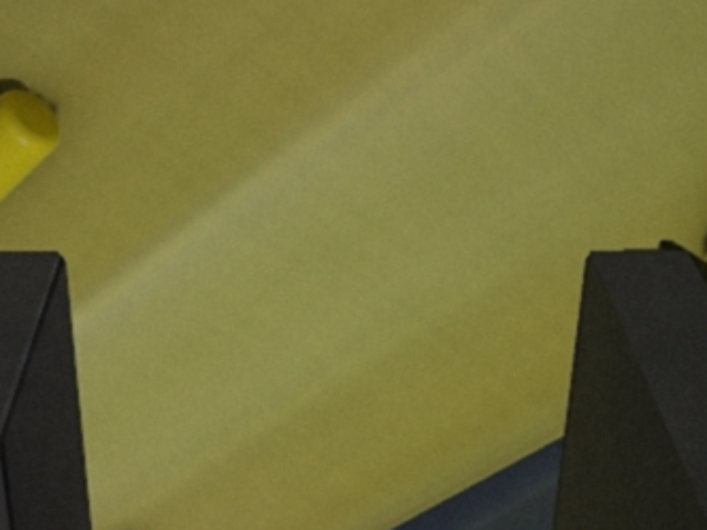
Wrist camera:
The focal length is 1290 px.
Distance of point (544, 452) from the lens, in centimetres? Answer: 38.2 cm.
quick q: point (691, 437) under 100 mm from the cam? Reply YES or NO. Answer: YES.
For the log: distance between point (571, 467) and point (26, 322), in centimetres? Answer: 3.7 cm.
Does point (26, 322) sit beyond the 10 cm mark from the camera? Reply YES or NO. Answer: NO.
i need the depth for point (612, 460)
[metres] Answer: 0.075 m.
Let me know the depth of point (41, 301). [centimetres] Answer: 7.3 cm.
